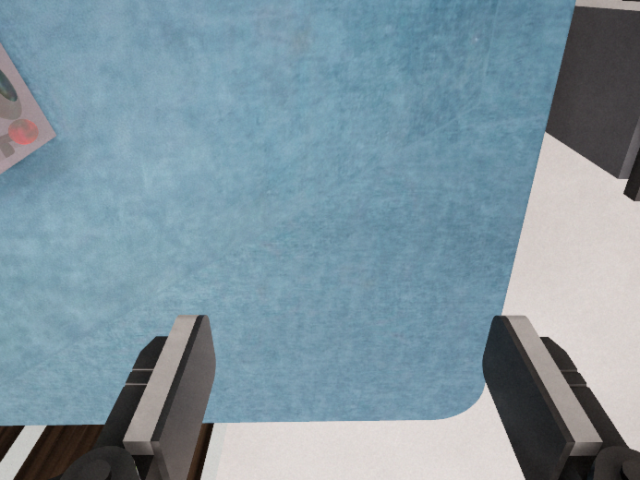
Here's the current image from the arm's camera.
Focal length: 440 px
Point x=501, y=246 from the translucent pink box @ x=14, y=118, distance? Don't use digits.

forty-five centimetres

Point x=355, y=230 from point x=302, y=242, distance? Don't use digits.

five centimetres

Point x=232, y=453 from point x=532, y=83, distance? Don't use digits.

one hundred eighty-one centimetres

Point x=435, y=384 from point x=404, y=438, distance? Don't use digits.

one hundred thirty-four centimetres

